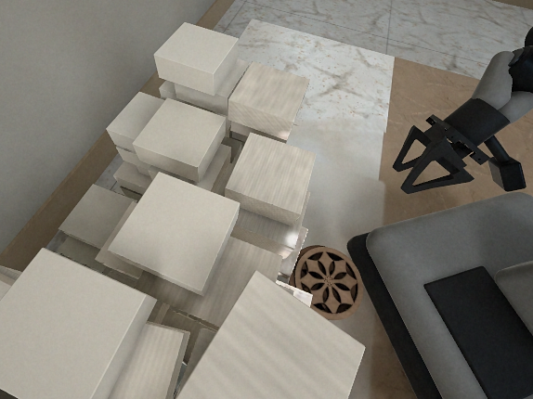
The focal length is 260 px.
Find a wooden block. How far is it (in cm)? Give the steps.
Pixel: (175, 129)
Edge pixels: (145, 125), (216, 151)
Size in the image = sqrt((216 - 145)^2 + (151 - 125)^2) = 76 px
Real size ≈ 10.8 cm
Distance from the camera = focal length * real size / size in the image = 260 * 10.8 / 76 = 36.9 cm
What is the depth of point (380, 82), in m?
1.14
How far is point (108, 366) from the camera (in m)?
0.18
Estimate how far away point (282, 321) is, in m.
0.18
